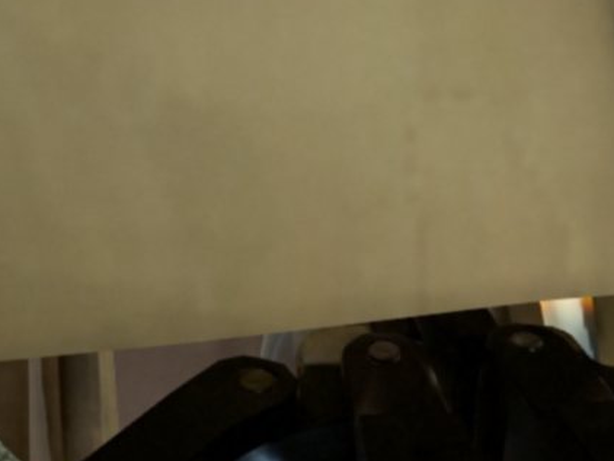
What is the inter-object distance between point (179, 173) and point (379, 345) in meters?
0.058

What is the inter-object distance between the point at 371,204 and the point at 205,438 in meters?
0.039

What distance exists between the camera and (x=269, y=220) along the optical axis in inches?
3.22

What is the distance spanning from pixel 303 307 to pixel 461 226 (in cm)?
2.0

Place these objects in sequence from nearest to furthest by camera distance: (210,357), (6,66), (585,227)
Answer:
(6,66) < (585,227) < (210,357)

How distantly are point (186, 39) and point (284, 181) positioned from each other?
1.6 cm

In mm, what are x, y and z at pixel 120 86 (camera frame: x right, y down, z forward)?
(-16, -12, 79)

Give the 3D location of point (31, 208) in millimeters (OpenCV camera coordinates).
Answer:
(-21, -2, 71)

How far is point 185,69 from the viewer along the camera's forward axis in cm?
8.3

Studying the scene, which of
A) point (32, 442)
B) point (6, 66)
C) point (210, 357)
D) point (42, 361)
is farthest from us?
point (210, 357)

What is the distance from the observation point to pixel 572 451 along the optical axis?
0.103 m

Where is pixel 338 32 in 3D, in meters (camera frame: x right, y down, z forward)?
(0.003, -0.020, 0.093)

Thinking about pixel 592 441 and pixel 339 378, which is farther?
pixel 339 378

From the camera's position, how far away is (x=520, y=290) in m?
0.092

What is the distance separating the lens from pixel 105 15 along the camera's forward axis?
0.080 meters

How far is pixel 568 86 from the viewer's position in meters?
0.106

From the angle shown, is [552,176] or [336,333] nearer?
[552,176]

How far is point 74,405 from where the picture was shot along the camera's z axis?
14.0 cm

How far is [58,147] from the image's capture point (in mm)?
74

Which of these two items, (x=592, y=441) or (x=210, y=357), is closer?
(x=592, y=441)

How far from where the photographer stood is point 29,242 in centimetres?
7.0

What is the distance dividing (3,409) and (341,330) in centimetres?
5.6
